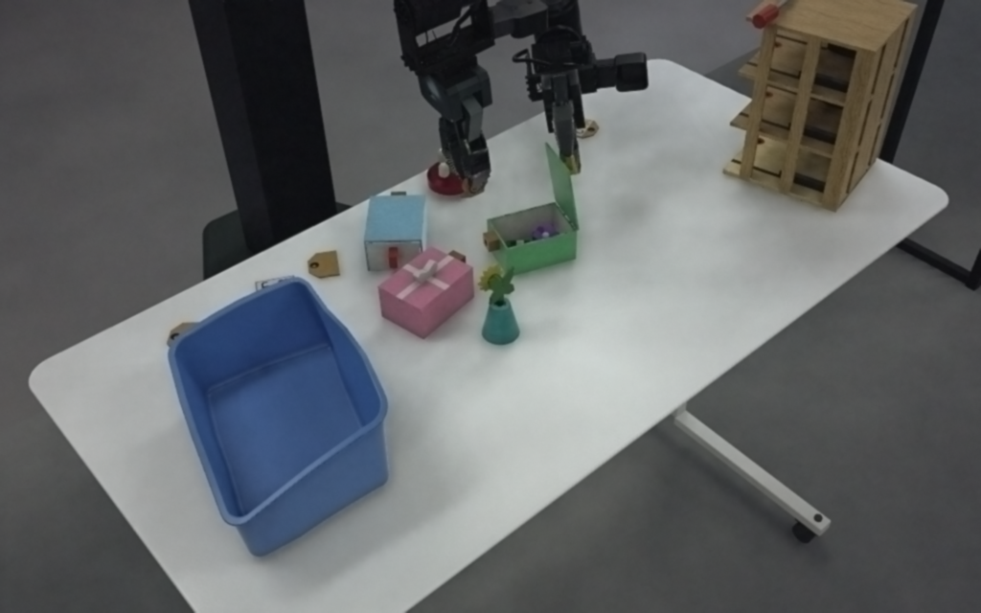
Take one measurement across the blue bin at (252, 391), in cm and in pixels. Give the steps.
Real size: about 20.5 cm
Edges: (198, 454), (372, 367)
Apparent size = sqrt((372 - 198)^2 + (454 - 367)^2) = 195 px
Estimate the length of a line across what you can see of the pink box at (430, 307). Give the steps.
Real size: about 12.0 cm
Edges: (383, 317), (471, 299)
Apparent size = sqrt((471 - 383)^2 + (317 - 299)^2) = 90 px
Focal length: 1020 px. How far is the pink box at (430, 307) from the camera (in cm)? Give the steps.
Depth = focal length * real size / apparent size = 1020 * 12.0 / 90 = 136.0 cm
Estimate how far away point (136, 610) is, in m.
1.925
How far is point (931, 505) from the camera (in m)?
2.065
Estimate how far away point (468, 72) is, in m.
1.164
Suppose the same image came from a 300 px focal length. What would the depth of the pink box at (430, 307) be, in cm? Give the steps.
Depth = focal length * real size / apparent size = 300 * 12.0 / 90 = 40.0 cm
